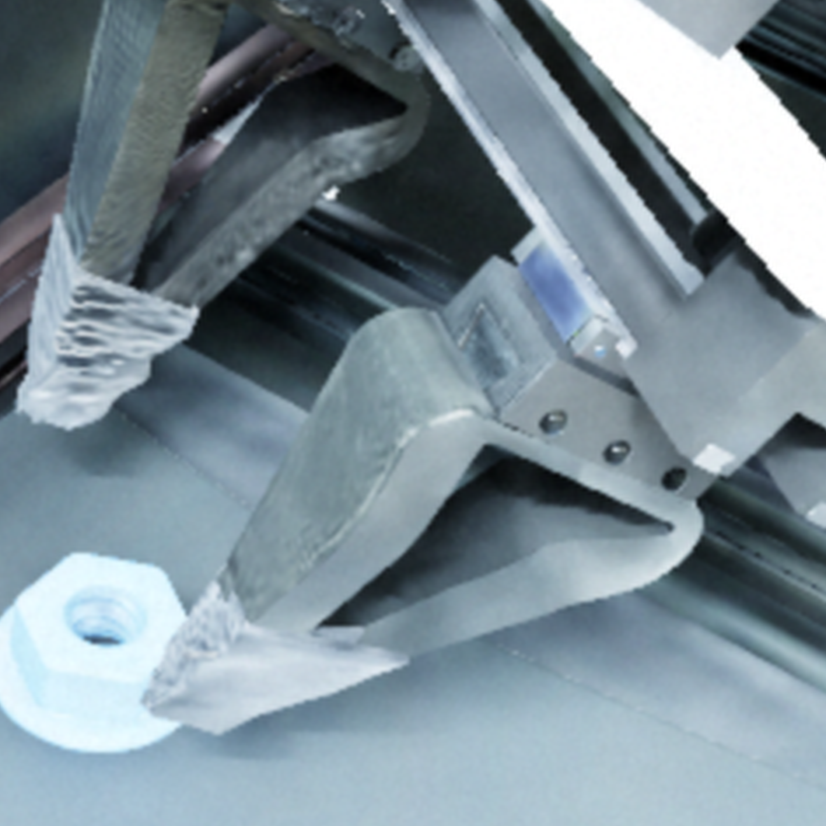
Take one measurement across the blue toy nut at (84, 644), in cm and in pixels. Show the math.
Actual size ≈ 3.2 cm
Edge pixels: (77, 752), (90, 555)
Size in the image = √((90 - 77)² + (752 - 555)²) = 197 px
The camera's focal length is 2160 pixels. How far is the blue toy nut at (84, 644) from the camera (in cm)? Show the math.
Depth = focal length · actual size / size in the image = 2160 · 3.2 / 197 = 35.1 cm
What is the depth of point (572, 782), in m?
0.35
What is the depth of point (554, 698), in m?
0.36
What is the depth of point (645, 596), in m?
0.39
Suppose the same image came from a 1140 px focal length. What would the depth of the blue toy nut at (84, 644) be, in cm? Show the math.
Depth = focal length · actual size / size in the image = 1140 · 3.2 / 197 = 18.5 cm
